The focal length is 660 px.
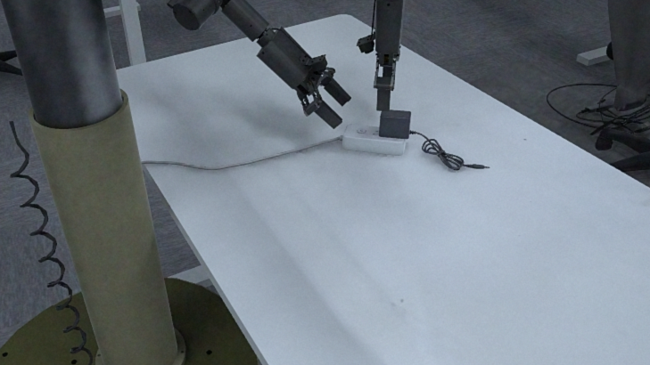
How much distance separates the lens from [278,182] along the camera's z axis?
1.217 metres

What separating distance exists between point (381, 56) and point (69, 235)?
61.9cm

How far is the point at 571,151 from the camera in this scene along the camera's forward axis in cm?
130.0

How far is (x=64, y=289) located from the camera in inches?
79.22

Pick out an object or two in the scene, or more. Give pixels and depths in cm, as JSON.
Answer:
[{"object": "white power strip", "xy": [362, 137], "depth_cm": 128.6}]

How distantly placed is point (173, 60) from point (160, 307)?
2.336 ft

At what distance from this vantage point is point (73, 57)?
890mm

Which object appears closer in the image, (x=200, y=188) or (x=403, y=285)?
(x=403, y=285)

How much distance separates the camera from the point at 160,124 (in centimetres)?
139.9

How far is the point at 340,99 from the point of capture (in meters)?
1.319

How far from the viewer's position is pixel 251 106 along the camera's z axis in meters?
1.459

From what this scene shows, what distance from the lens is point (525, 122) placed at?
4.562ft

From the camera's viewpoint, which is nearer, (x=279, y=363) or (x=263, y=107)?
(x=279, y=363)

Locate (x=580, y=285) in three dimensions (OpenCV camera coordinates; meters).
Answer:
(0.367, 0.151, 1.006)

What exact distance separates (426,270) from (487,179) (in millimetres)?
277

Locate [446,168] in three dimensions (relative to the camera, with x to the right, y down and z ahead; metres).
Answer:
(0.221, -0.025, 1.255)

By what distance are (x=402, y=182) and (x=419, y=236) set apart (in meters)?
0.151

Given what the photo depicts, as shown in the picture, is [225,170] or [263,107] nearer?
[225,170]
